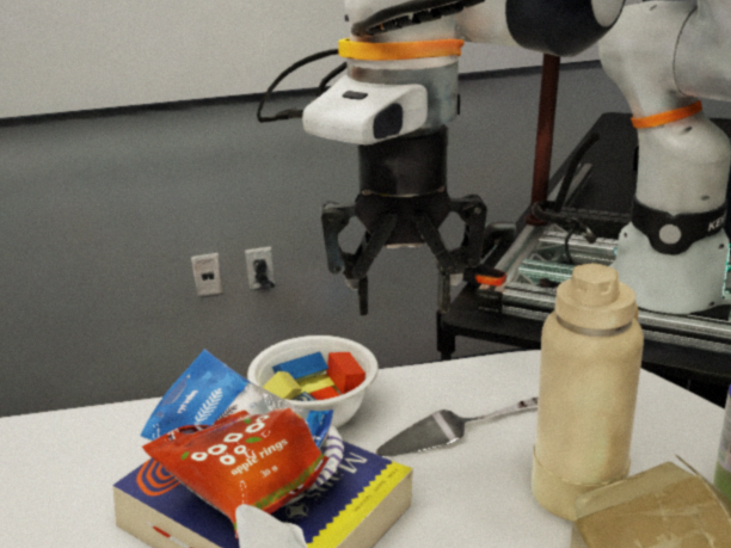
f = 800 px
Between the long blue block at pixel [305, 365] and the tan water bottle lid at pixel [593, 309], the one closer to the camera is the tan water bottle lid.
Checking the spot at [682, 112] against the spot at [229, 411], the farther from the camera turns out to be the spot at [682, 112].
From the viewpoint of this photo, the red snack bag at pixel [265, 473] is 71.3 cm away.
From the lens, the spot at [564, 462] is about 78.0 cm away.
The straight-line distance between the spot at [564, 462] and the long blue block at pixel [305, 365] is 34.3 cm.
The distance from the camera to the spot at [249, 197] is 206.8 cm.
